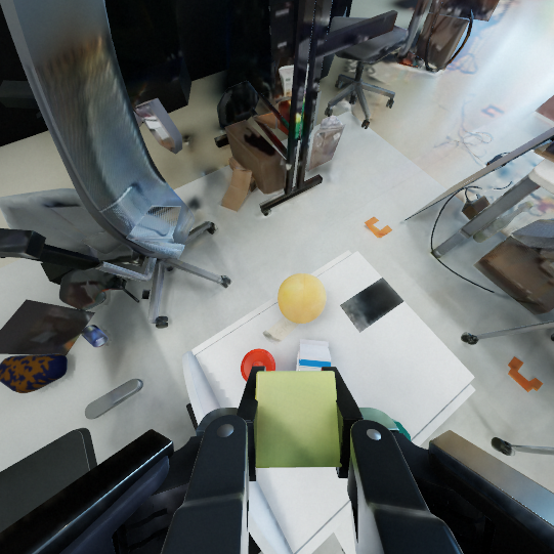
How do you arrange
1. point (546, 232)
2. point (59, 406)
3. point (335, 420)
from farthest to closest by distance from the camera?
point (546, 232) → point (59, 406) → point (335, 420)

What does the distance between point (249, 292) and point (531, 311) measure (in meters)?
1.580

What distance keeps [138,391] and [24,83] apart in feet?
3.824

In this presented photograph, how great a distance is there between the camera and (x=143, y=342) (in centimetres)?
110.7

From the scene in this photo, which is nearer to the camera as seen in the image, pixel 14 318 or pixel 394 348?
pixel 394 348

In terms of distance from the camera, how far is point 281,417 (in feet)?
0.232

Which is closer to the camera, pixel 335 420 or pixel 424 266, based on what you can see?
pixel 335 420

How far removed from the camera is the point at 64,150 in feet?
1.421

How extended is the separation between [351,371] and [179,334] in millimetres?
1060

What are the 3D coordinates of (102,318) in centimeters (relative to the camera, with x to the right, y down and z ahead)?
(-94.1, 23.4, 116.8)

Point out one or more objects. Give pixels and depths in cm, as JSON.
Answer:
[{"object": "yellow ball", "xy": [300, 304], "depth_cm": 25.0}, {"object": "yellow block", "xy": [301, 417], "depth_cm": 7.0}]

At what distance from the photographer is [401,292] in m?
1.166

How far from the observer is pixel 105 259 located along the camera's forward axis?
85.2 cm

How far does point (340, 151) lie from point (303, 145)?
70.2 centimetres

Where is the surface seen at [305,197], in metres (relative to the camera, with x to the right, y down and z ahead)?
(0.211, -0.553, 1.476)

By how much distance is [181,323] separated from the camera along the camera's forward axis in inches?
44.95

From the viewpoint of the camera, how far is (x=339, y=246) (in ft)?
4.281

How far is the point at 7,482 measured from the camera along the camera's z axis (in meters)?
0.326
